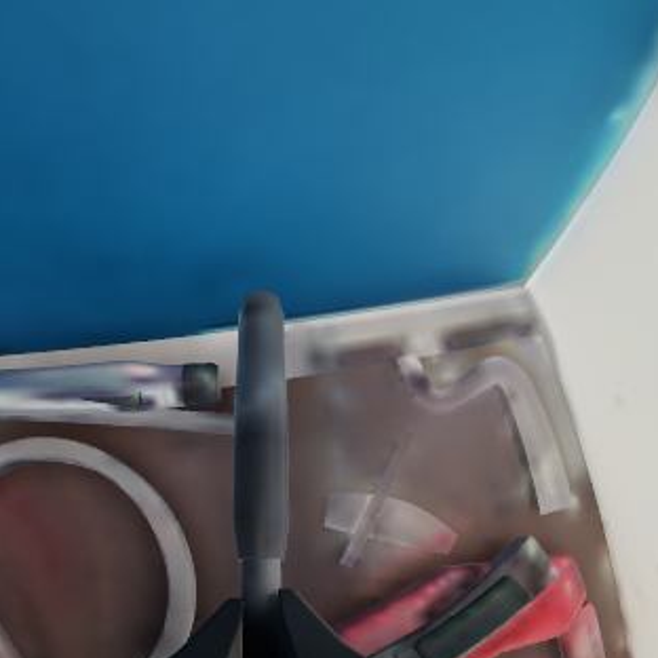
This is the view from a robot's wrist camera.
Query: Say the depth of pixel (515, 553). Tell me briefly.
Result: Estimated at 128 mm.
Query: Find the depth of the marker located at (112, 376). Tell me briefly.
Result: Depth: 141 mm.
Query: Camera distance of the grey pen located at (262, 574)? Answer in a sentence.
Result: The grey pen located at (262, 574) sits about 89 mm away.
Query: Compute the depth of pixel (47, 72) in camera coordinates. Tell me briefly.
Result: 68 mm from the camera.
